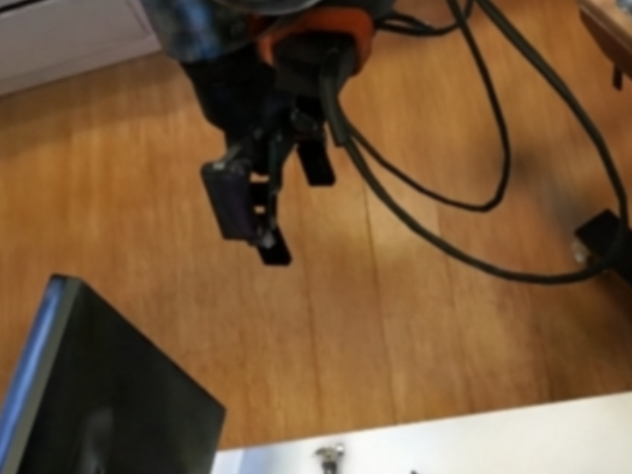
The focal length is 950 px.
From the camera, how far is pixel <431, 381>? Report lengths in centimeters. ~173 cm
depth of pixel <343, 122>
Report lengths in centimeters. ~53 cm
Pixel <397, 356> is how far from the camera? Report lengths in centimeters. ~177 cm
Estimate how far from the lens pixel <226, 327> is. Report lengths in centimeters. ~188 cm
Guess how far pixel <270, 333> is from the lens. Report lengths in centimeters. ~185 cm
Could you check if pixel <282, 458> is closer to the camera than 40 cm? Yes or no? no
